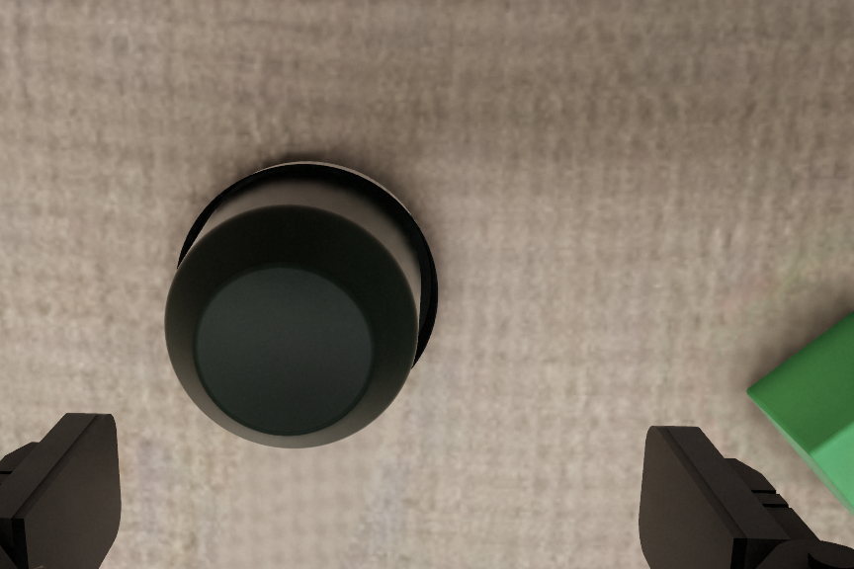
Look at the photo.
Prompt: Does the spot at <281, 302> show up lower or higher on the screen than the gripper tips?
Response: The spot at <281, 302> is higher in the photo.

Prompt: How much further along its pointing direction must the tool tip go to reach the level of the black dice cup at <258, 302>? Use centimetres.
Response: 8.0 centimetres or so.

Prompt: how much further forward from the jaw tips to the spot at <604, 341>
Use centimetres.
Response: 15.2 centimetres from the fingertips.

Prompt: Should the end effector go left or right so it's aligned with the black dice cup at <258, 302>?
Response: It's left for the black dice cup at <258, 302>.

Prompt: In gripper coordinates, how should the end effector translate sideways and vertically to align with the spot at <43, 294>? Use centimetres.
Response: You'd move 11.5 centimetres left and 1.3 centimetres down.

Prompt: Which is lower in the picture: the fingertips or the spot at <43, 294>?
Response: The fingertips are lower in the picture.

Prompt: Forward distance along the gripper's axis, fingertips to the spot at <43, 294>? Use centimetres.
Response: Around 15.0 centimetres forward.

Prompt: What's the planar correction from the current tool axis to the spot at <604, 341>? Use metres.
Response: Shift 0.073 metres right and 0.027 metres down.

